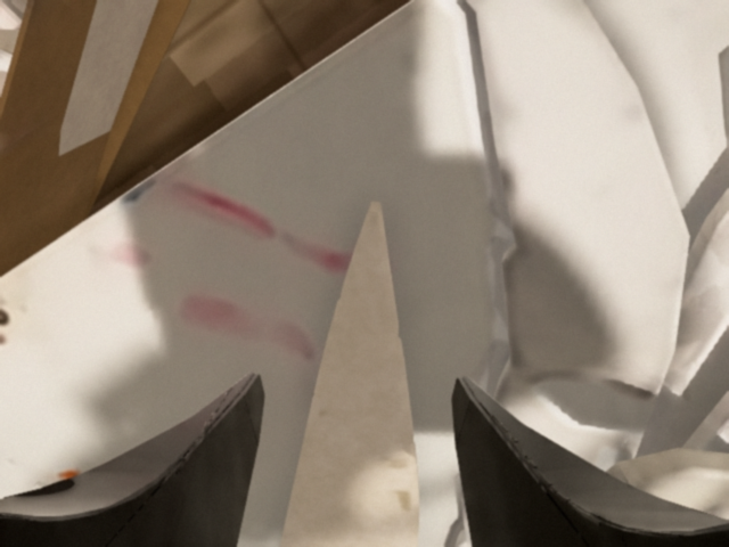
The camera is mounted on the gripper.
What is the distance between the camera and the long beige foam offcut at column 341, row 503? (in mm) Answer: Around 207 mm.
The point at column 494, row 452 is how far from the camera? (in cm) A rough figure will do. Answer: Around 11 cm.
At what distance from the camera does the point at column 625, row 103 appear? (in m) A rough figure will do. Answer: Around 0.13 m.
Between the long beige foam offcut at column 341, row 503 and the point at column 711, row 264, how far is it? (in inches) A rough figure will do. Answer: Around 6 in.
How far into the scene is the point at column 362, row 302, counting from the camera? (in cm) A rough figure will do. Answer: Around 17 cm.
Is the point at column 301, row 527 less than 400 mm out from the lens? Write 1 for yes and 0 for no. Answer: 1
